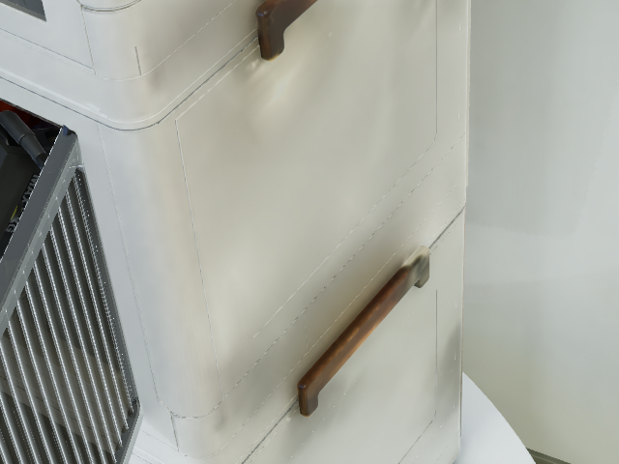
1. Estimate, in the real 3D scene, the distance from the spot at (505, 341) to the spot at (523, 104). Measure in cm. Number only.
26.5
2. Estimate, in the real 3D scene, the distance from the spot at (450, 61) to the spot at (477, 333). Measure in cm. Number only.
45.0
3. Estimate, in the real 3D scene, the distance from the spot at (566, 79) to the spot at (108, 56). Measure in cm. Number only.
50.5
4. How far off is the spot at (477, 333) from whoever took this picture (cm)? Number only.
126.3
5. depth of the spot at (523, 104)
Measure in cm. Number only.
106.5
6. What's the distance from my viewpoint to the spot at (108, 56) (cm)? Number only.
60.4
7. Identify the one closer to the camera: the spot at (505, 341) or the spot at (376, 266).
spot at (376, 266)
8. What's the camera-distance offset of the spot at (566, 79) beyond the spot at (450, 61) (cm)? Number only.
17.2
